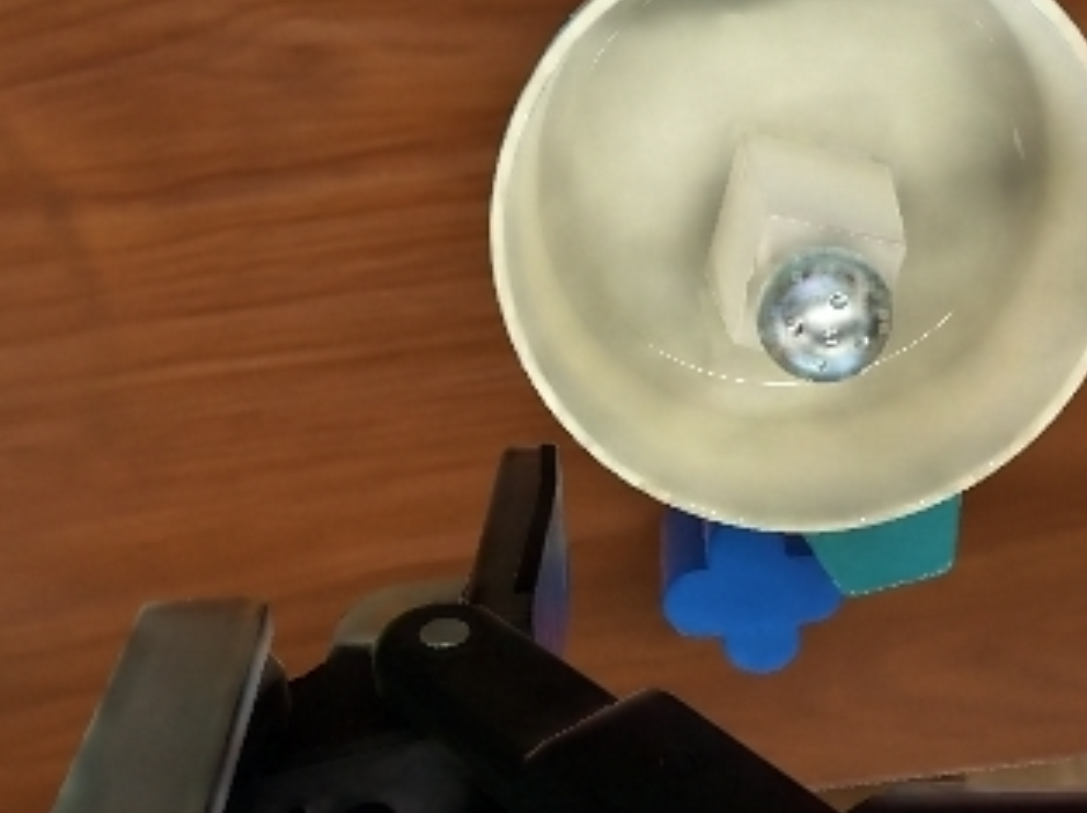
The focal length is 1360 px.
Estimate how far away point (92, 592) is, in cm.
36.7
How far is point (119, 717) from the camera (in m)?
0.099
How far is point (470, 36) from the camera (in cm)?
30.7
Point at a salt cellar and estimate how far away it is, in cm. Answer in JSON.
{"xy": [810, 210], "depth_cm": 26.8}
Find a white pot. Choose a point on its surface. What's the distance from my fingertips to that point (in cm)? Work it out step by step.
Where the fingertips would meet: pixel (917, 465), depth ≈ 17.3 cm
White pot: pixel (974, 85), depth ≈ 30.8 cm
Ahead = object depth - fingertip depth = 30.8 - 17.3 = 13.5 cm
Right of the fingertips ≈ 3.8 cm
Down from the fingertips ≈ -8.3 cm
Total distance = √(ahead² + right² + down²) = √(13.5² + 3.8² + (-8.3)²) = 16.3 cm
